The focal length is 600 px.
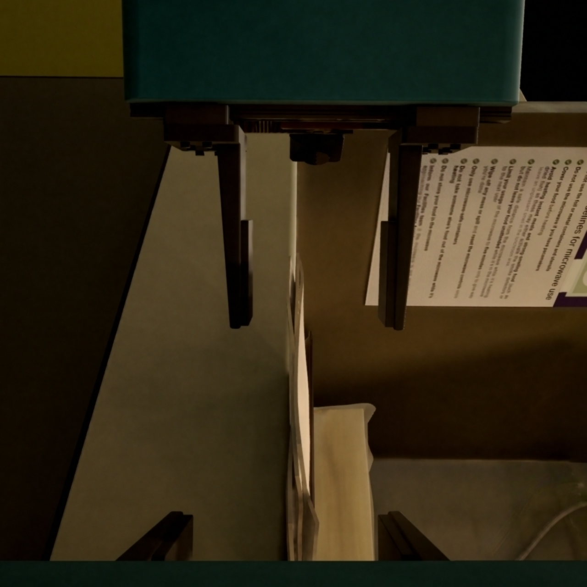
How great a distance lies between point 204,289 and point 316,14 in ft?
0.55

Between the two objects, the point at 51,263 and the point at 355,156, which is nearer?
the point at 51,263

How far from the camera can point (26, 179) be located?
17.71 inches

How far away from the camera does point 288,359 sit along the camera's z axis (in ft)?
0.98

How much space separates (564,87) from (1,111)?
93.5 cm

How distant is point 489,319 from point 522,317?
1.46 inches

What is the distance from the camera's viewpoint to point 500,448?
911 millimetres

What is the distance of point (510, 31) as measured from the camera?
8.15 inches

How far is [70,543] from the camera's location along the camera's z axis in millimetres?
235

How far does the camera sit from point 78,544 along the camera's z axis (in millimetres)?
234

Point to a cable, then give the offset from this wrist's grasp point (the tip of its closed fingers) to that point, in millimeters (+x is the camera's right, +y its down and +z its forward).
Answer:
(571,508), offset (385, 219, 651)

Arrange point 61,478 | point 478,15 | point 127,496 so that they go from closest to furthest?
1. point 478,15
2. point 127,496
3. point 61,478

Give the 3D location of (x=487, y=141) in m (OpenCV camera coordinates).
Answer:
(0.174, -0.136, 0.540)

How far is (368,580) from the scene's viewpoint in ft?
0.29

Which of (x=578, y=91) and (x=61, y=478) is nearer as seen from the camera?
(x=61, y=478)

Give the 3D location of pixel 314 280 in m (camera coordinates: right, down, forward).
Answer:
(0.023, -0.014, 0.664)

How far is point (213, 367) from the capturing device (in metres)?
0.30
